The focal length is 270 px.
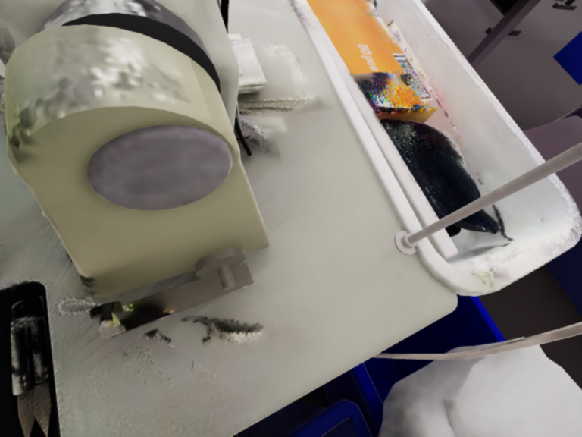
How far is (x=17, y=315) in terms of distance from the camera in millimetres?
222

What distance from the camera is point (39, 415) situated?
20.5 cm

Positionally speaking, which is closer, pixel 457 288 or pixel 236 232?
pixel 236 232

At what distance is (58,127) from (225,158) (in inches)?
2.20

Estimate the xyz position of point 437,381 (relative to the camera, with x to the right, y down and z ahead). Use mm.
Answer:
(248, 274, 457)

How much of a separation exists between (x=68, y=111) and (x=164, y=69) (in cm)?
3.6

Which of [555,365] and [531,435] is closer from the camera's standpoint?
[531,435]

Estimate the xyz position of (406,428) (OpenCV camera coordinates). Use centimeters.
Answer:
(17.4, 31.5, 40.7)

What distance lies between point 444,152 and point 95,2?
1.786ft

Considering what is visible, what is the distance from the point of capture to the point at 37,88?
3.23 inches

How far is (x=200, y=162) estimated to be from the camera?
114mm

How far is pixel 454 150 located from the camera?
0.525 meters

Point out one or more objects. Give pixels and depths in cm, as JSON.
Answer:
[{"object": "thread snips", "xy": [35, 314], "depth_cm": 22.6}, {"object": "white rectangular block", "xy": [253, 70], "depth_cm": 35.7}]

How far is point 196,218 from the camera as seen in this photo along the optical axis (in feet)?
0.554

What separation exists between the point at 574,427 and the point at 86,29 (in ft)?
2.241

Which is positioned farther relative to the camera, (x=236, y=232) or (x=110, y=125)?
(x=236, y=232)

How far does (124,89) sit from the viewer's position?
8.6 cm

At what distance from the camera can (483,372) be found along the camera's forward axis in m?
0.438
